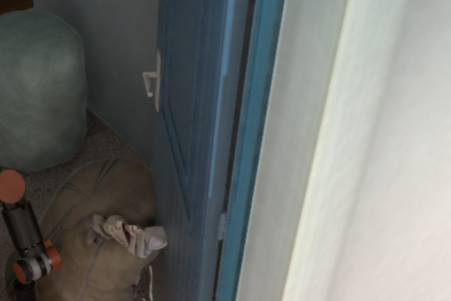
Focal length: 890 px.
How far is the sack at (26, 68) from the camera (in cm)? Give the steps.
True span ≈ 72.1 cm
Opposite edges: (21, 11), (35, 170)
Span in pixels = √((35 − 21)² + (170 − 11)²) = 160 px
Depth = focal length × true span ÷ span in pixels = 890 × 72.1 ÷ 160 = 401.1 cm
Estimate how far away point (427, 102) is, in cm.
218.2
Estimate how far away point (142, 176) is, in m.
3.44
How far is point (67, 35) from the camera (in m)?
3.92
